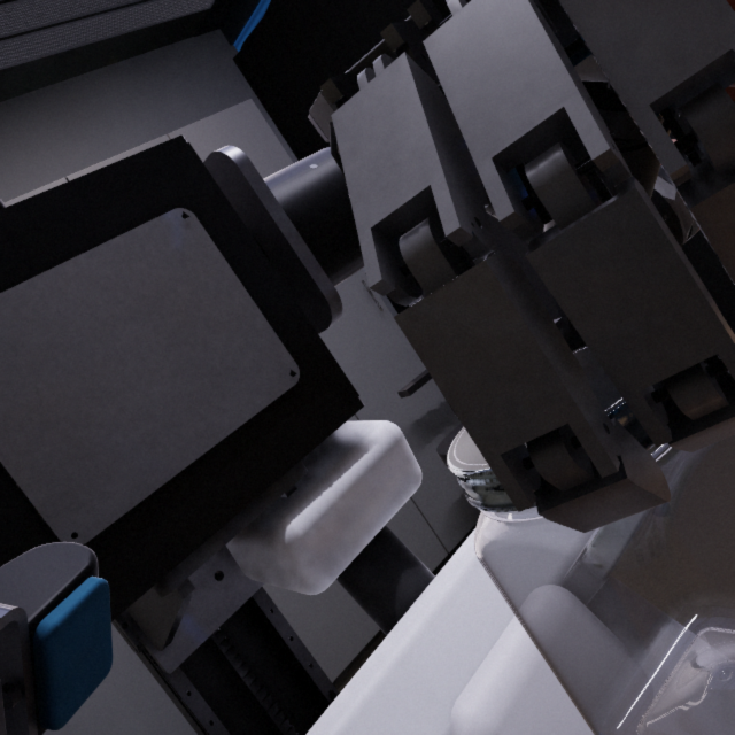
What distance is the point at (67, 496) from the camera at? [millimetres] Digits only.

485

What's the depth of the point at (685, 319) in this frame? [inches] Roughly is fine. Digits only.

6

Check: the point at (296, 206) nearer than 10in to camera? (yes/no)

no

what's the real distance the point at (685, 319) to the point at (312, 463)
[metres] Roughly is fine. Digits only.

0.52

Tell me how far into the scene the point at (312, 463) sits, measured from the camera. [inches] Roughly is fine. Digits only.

26

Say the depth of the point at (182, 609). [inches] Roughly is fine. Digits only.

23

